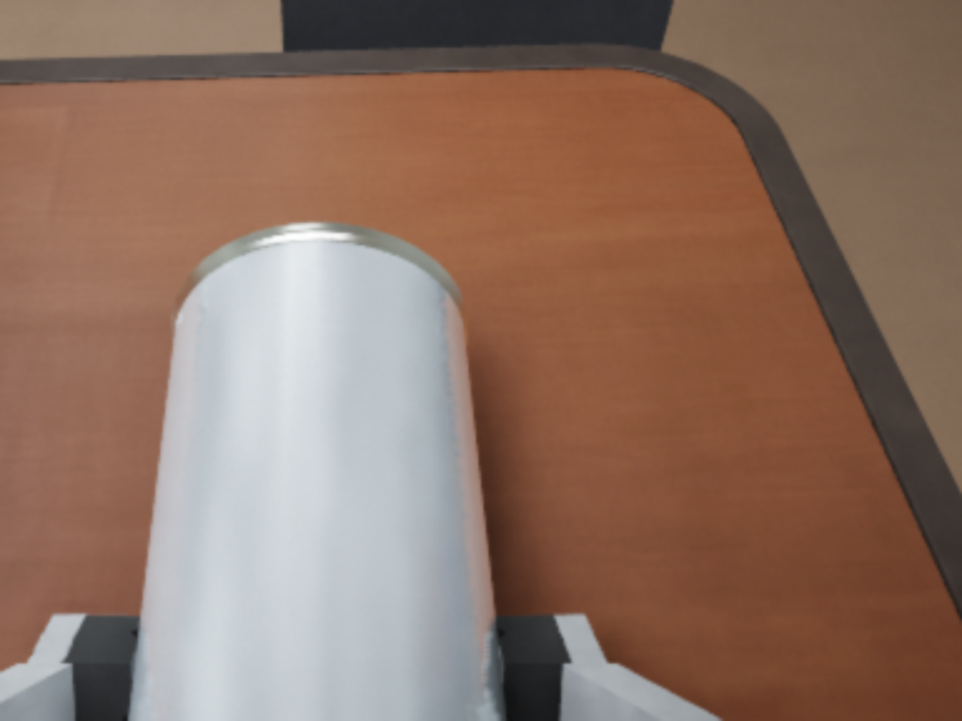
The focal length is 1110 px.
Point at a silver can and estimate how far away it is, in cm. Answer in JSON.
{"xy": [354, 519], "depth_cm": 14.5}
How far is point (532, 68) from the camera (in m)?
0.301
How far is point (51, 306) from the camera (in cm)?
24.3
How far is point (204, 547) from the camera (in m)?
0.147
